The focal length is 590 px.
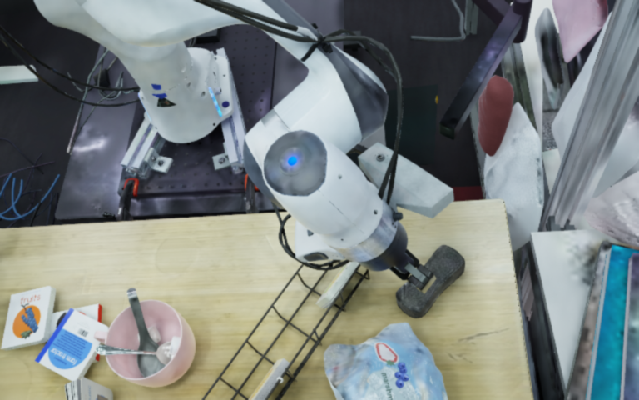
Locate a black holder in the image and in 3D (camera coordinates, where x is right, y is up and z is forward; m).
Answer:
(279, 378), at (-0.056, -0.248, 0.820)

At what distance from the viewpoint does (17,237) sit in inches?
45.41

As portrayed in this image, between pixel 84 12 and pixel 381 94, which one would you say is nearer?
pixel 381 94

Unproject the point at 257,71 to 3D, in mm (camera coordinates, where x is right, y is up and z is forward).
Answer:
(-137, 284, 1304)

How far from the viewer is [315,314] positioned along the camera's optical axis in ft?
3.20

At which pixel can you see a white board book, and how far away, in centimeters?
(37, 312), 103.7 centimeters

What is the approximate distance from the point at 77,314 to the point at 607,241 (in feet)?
3.00

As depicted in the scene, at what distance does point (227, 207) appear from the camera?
1.17 meters

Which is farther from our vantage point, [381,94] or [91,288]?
[91,288]

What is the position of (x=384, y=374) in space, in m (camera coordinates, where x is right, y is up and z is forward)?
(0.092, -0.245, 0.831)

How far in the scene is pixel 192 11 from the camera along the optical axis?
0.56m

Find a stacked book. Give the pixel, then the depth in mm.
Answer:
[580,382], 876 mm

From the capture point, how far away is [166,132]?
3.799 feet

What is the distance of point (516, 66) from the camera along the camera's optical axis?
1439 millimetres

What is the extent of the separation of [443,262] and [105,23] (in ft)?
2.03

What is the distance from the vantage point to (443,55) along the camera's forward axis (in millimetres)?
2174

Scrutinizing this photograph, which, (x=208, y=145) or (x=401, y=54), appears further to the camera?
(x=401, y=54)

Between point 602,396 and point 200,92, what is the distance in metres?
0.83

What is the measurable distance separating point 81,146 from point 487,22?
157.2 centimetres

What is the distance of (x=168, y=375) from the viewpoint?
0.90m
